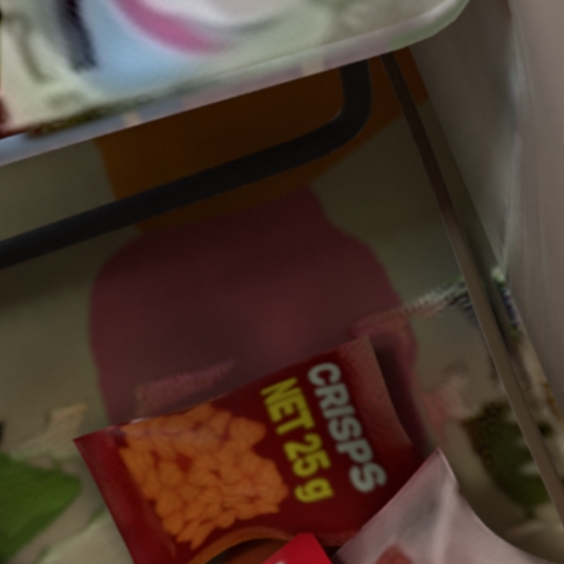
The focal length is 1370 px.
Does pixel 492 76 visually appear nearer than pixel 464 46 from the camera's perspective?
Yes

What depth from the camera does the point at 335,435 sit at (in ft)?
1.564

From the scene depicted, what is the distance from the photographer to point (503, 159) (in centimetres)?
44.8

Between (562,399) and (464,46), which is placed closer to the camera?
(464,46)

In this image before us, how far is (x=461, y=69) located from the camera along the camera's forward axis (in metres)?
0.467

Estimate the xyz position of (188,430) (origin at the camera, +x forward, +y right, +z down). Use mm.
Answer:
(483, -32, 52)

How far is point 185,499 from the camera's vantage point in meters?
0.476

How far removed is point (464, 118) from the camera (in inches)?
19.38

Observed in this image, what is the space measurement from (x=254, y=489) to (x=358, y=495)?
0.035 metres

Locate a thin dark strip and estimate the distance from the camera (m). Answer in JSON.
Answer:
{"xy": [487, 324], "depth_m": 0.498}

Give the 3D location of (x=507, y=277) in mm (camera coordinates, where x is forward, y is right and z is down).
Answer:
(515, 85, -2)

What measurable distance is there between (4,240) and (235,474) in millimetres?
143

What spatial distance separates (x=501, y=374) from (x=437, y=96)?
116mm

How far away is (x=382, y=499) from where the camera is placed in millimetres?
467

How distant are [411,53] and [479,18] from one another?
0.489ft

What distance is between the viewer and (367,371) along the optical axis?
0.493 m

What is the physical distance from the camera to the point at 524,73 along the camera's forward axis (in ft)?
1.244

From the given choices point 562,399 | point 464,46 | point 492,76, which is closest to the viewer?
point 492,76
